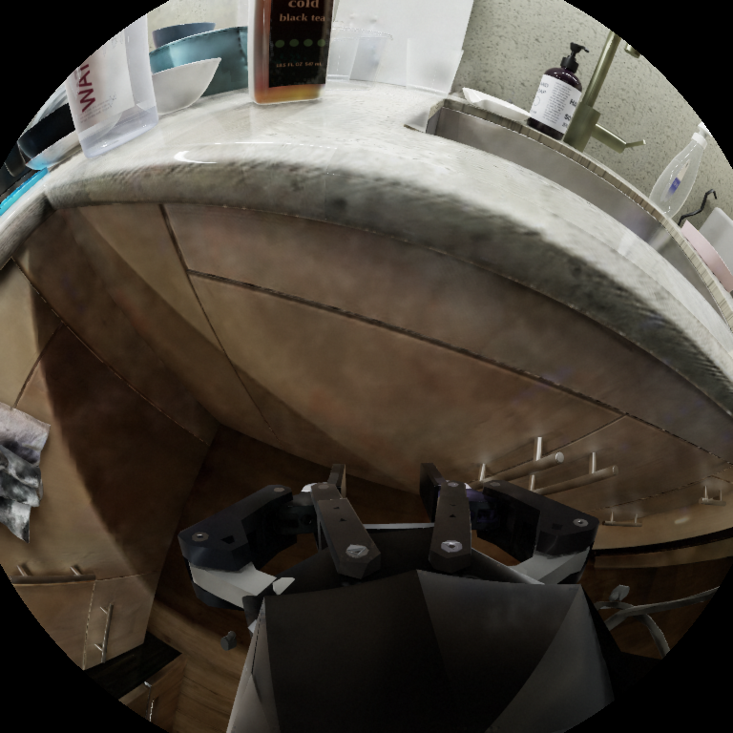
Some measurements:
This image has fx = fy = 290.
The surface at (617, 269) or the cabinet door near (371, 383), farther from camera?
the cabinet door near (371, 383)

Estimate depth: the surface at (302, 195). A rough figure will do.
10 centimeters

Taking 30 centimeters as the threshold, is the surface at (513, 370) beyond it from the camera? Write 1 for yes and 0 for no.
0

